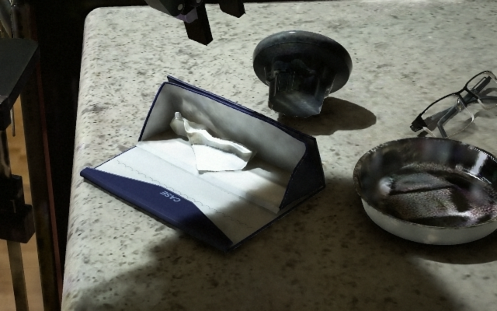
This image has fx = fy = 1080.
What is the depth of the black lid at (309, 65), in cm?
99.1
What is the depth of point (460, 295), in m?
0.79
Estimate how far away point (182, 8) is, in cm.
79.6
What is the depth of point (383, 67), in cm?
110.1
